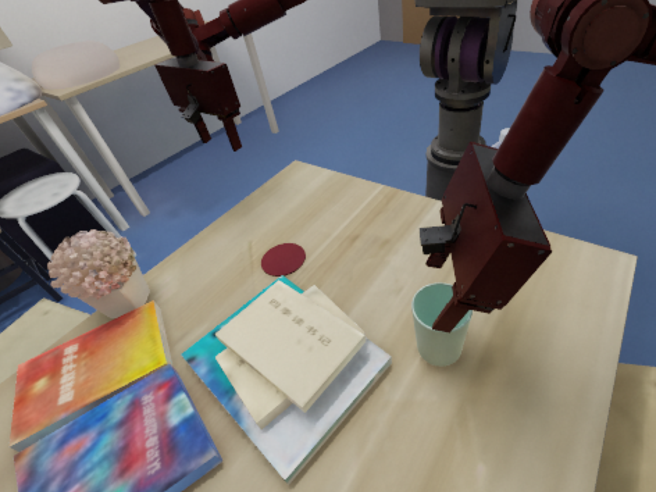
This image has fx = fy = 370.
Question: Teleop here, how wide is the cream notepad at pixel 293,337 so I can set the jaws in mm?
Answer: 126

Question: Determine whether the pink flowers is narrower than 100 mm. Return a boolean.
Answer: False

Question: Which is nearer to the camera, would you say: the orange book at pixel 88,378 or the blue book at pixel 66,482?
Answer: blue book

